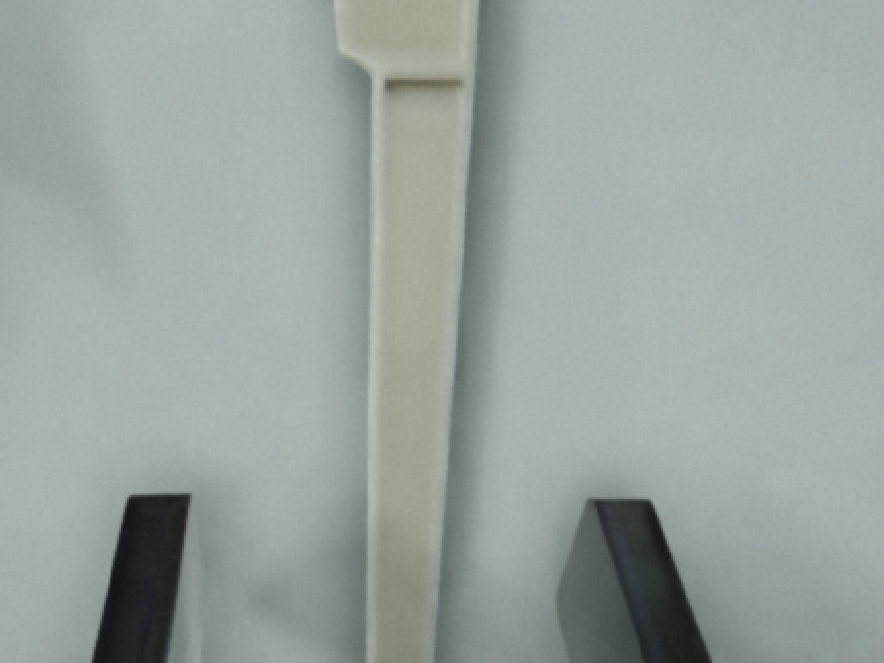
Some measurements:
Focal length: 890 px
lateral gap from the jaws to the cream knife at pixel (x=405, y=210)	0.003 m to the right
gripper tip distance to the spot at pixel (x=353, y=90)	0.053 m
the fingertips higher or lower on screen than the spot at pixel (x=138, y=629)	higher
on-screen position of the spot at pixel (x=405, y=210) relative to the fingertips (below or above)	above
